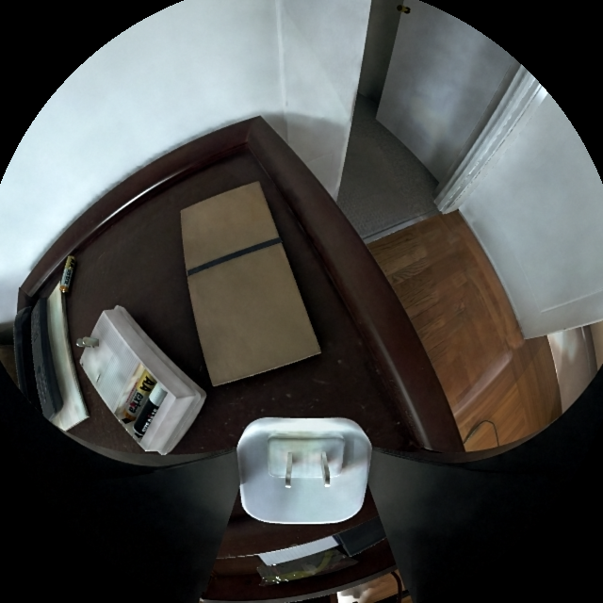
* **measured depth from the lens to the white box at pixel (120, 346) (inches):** 5.0
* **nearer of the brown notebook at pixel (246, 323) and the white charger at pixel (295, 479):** white charger
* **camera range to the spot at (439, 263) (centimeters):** 91.2
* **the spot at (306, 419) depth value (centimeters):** 9.1
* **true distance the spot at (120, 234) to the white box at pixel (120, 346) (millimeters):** 162
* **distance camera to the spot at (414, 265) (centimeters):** 90.8
